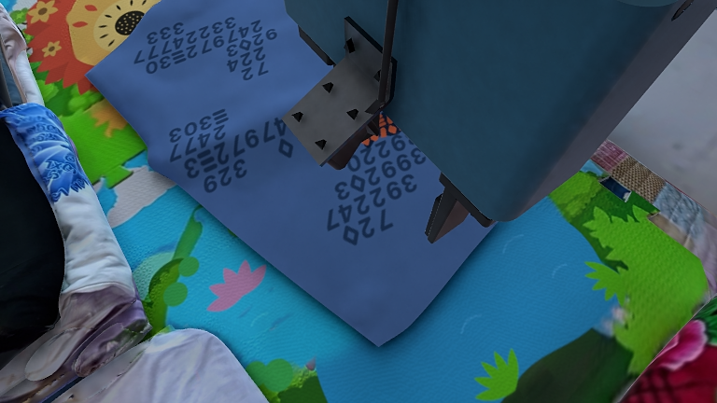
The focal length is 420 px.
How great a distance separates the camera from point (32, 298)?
39.0 centimetres

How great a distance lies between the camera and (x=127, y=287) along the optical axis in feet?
1.47

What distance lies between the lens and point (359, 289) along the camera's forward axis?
456 millimetres

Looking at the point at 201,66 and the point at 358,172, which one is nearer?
the point at 358,172

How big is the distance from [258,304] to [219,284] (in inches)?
2.13

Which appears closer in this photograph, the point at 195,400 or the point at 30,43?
the point at 195,400

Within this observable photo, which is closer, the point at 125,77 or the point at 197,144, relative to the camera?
the point at 197,144

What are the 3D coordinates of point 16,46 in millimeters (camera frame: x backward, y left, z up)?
(-643, 524, 238)

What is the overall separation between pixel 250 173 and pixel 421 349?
29.1cm

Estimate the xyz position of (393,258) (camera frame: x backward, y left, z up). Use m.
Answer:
(-0.469, -0.039, -0.064)

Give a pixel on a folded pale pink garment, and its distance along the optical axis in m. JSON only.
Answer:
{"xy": [18, 43], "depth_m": 0.649}

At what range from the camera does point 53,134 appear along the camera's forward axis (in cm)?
51.2

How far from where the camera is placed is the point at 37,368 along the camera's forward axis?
39.9 cm

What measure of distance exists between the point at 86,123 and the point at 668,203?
77.2 cm

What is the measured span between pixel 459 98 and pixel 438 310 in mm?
366

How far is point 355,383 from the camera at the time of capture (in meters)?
0.43

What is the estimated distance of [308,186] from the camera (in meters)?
0.52

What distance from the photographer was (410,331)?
443 mm
